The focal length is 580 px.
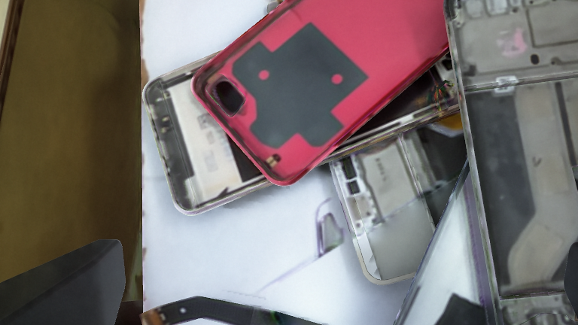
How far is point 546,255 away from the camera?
0.773ft

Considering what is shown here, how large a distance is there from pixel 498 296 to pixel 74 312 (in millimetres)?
185

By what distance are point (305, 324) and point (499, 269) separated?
90 mm

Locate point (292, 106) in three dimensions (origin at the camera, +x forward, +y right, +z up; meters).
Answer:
(0.276, 0.002, 0.027)

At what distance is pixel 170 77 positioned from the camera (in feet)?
0.974

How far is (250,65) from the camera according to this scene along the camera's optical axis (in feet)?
0.942

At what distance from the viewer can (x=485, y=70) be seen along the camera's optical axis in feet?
0.830

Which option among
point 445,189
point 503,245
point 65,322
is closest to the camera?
point 65,322

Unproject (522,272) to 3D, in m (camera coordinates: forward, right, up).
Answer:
(0.235, 0.095, -0.045)

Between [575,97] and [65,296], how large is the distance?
23.0 centimetres

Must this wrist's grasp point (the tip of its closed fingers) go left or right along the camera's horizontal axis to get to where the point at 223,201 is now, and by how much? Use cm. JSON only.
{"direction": "left", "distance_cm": 4.1}

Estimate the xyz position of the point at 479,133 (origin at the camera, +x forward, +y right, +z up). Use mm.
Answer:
(250, 83, 13)

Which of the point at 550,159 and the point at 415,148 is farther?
the point at 415,148

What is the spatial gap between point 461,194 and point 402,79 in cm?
6.1

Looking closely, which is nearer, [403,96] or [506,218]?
[506,218]

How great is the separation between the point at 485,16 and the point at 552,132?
0.194 feet

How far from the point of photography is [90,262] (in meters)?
0.095

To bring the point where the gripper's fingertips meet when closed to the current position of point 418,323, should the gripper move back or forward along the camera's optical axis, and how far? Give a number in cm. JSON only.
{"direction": "forward", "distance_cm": 12.9}

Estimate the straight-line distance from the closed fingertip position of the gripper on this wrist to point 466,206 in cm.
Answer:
15.2

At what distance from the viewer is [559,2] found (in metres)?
0.255

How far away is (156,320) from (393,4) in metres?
0.192

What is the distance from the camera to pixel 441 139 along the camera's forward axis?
27.2 cm

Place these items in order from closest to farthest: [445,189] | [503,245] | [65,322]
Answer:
[65,322], [503,245], [445,189]

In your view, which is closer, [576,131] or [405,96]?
[576,131]

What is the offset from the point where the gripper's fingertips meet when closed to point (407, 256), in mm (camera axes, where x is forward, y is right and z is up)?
(149, 43, -22)

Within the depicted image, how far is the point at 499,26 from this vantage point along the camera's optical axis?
0.256 m

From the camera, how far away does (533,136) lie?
0.246 meters
